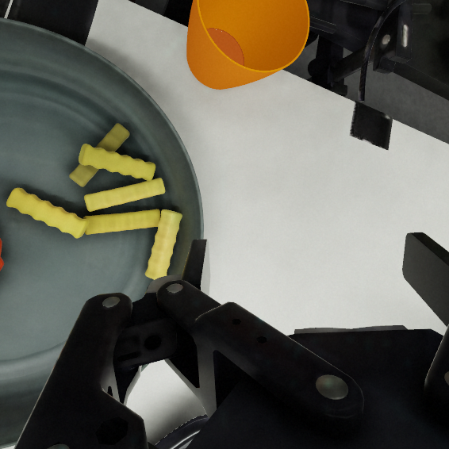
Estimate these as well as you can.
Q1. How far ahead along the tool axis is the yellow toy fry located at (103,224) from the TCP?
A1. 7.7 cm ahead.

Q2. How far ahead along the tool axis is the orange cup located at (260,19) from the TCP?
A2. 15.0 cm ahead.

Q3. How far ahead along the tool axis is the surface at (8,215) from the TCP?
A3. 6.8 cm ahead.

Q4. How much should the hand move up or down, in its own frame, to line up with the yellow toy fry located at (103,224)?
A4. The up/down offset of the yellow toy fry located at (103,224) from the tool axis, in the gripper's frame, is 2.0 cm down.

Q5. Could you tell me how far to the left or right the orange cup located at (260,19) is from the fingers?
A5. 1.1 cm left to line up with the orange cup located at (260,19).

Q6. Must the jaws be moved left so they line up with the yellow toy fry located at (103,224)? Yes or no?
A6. yes

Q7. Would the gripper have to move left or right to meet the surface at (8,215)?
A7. That's left.

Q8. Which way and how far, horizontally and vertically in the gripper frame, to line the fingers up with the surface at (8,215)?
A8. To line the gripper up with the surface at (8,215) in its own frame, it should move 18.0 cm left and 1.0 cm down.

